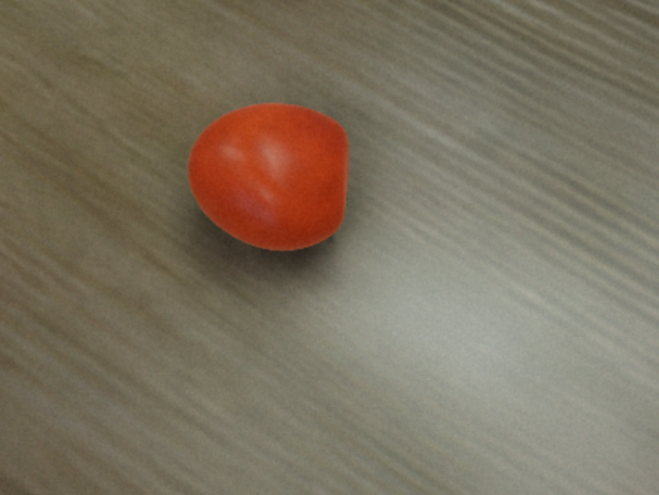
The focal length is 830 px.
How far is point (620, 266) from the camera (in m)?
0.22
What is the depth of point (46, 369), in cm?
21.5
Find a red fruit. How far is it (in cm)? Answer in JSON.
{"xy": [233, 170], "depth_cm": 19.3}
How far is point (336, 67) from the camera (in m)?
0.25
